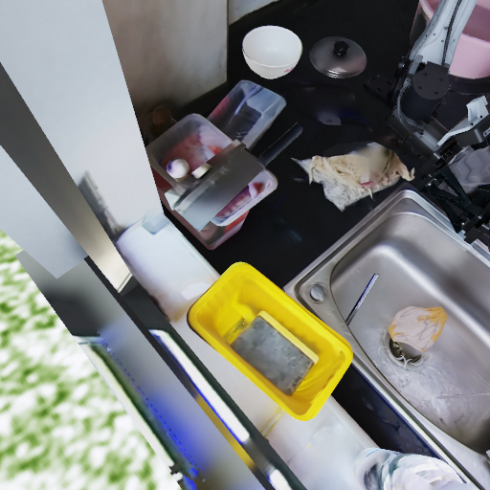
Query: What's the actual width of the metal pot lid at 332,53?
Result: 159 mm
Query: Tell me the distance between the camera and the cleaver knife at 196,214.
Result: 624 mm
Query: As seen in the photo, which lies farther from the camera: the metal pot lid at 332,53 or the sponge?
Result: The metal pot lid
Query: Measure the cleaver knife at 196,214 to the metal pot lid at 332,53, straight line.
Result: 724 mm
